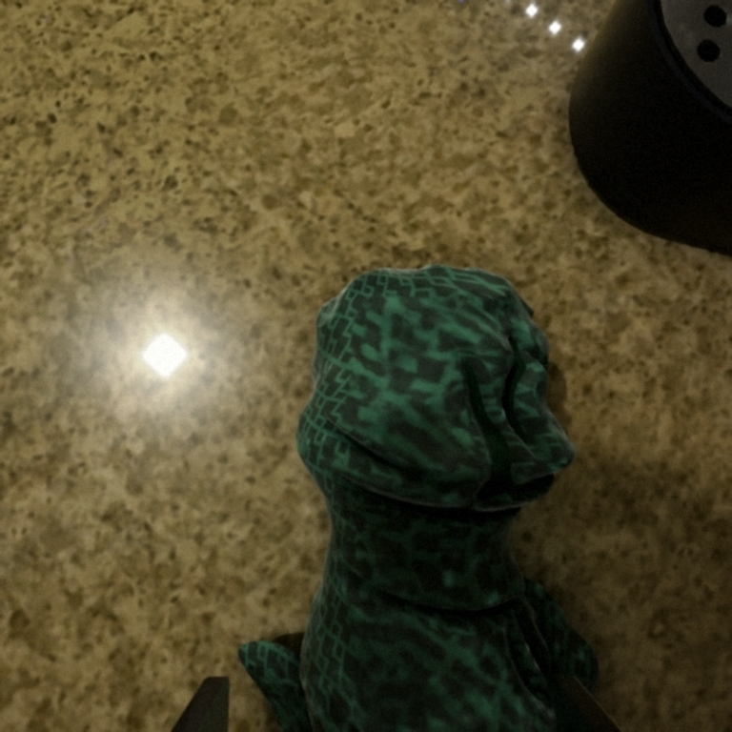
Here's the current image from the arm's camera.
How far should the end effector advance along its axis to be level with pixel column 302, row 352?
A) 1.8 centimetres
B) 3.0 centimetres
A
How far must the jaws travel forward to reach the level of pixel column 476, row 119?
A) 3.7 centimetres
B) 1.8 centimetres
B
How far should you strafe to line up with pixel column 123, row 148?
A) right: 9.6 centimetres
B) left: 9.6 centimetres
B
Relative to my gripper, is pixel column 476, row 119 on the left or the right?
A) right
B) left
A
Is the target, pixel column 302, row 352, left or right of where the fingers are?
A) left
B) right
A
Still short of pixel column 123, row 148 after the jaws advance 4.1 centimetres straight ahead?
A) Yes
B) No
B
